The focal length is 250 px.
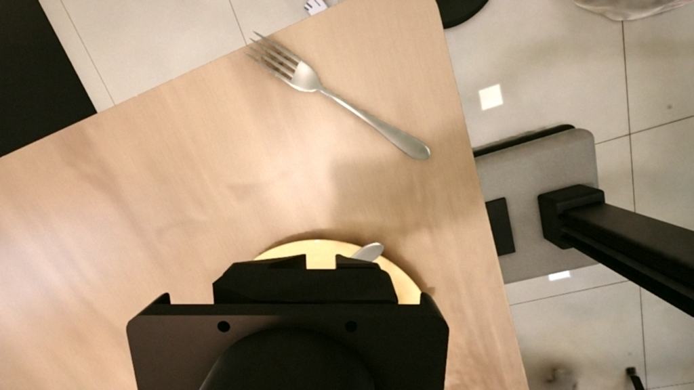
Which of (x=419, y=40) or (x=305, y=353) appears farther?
(x=419, y=40)

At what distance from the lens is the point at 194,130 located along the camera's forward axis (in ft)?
0.789

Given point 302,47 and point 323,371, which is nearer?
point 323,371

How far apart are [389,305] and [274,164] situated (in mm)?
192

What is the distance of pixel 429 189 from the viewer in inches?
9.36

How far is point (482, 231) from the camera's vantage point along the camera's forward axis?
0.801 ft

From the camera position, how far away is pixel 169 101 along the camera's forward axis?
0.771ft

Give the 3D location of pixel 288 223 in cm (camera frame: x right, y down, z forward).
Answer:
(-6.0, 2.9, 25.8)

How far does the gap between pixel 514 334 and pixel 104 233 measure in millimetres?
461

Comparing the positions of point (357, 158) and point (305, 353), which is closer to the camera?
point (305, 353)

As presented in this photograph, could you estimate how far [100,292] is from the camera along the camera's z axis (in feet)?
0.984

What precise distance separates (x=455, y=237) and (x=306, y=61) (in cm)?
21.4

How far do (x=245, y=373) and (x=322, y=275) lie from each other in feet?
0.140

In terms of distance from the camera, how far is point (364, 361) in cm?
8.1

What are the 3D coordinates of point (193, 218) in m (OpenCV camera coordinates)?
(-0.162, 0.025, 0.265)

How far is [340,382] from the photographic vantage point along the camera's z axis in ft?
0.218

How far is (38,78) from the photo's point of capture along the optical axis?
1.006 m
